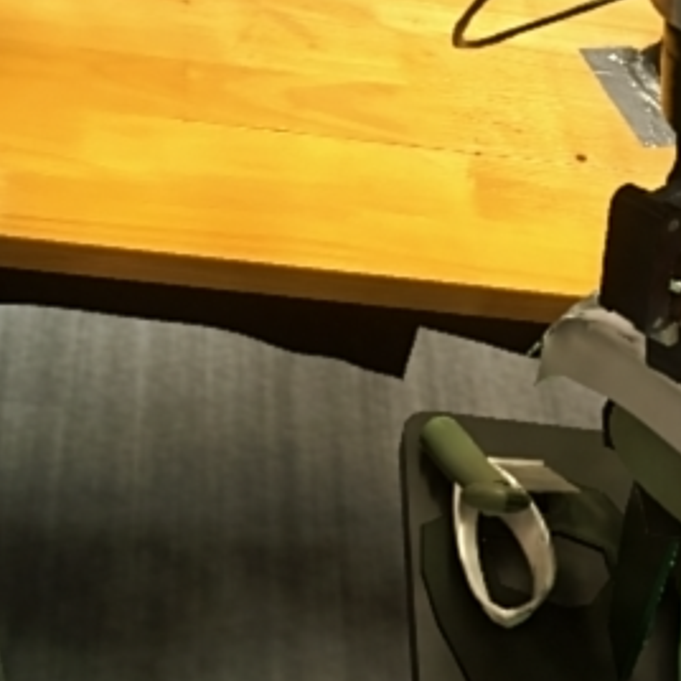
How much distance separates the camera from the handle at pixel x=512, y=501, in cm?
95.5

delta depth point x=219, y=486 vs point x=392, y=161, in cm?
90.2

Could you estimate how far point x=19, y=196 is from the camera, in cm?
110.2

